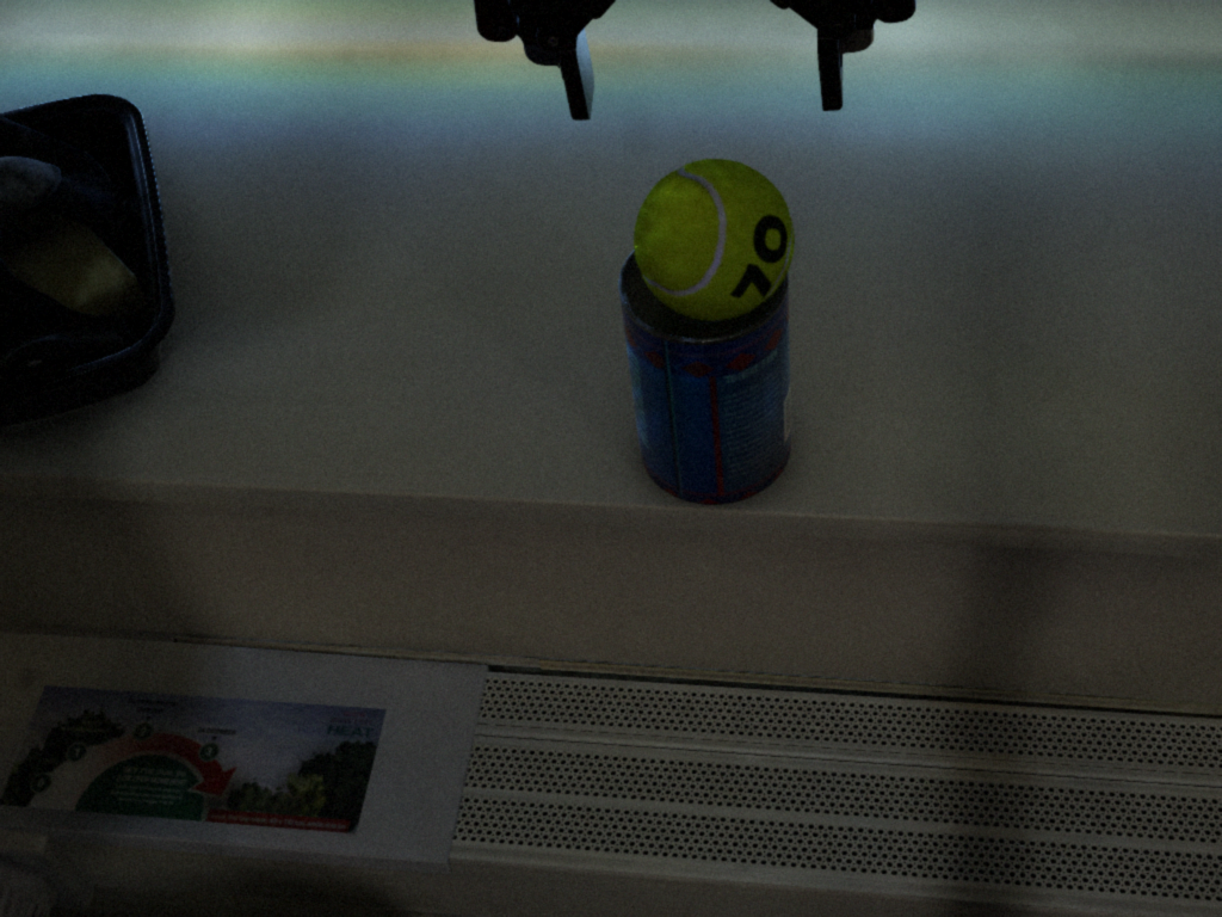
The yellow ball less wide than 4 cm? No.
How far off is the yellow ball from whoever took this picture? About 69 cm.
